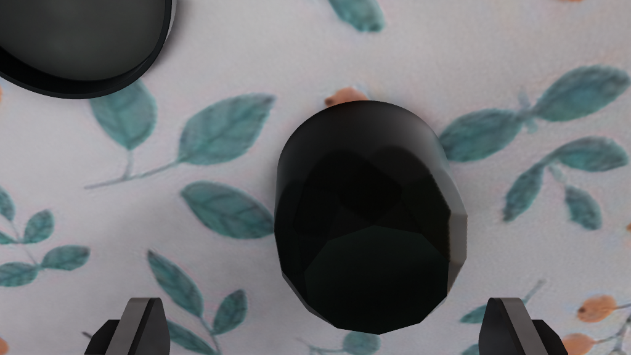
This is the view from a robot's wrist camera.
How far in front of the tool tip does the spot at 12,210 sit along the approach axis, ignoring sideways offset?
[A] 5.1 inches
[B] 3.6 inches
B
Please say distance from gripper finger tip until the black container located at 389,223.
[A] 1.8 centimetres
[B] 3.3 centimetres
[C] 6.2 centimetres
B
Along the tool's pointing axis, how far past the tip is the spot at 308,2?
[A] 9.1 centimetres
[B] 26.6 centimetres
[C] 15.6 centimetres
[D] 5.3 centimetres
A
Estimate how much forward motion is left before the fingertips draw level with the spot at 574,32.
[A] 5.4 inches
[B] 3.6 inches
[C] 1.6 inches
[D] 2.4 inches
B
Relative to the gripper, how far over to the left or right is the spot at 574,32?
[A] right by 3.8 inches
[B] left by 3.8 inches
A
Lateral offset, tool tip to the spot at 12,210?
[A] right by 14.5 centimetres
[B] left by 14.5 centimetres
B
